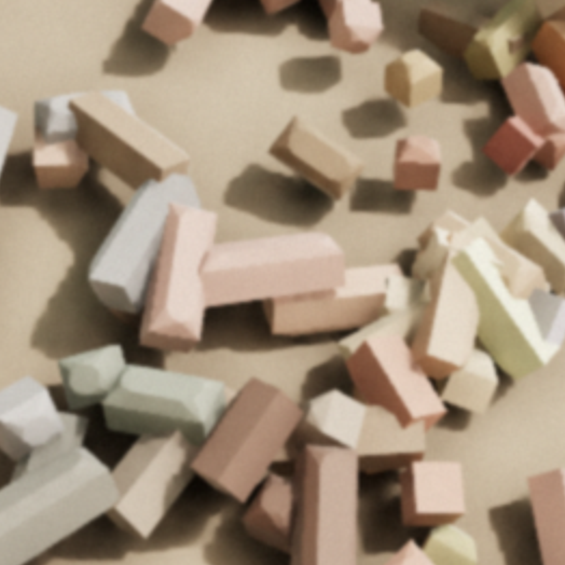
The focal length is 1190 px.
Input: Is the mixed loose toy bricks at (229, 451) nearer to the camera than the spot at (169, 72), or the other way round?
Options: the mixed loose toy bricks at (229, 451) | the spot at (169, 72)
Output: the mixed loose toy bricks at (229, 451)
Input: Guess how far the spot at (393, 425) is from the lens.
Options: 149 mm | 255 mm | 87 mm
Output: 149 mm
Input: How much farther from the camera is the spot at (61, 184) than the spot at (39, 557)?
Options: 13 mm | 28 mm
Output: 28 mm
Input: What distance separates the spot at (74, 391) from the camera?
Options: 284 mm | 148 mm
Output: 148 mm
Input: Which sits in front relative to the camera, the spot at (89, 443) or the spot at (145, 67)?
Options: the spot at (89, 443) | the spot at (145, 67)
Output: the spot at (89, 443)
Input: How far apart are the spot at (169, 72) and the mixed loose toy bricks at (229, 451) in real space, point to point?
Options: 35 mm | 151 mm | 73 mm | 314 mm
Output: 73 mm
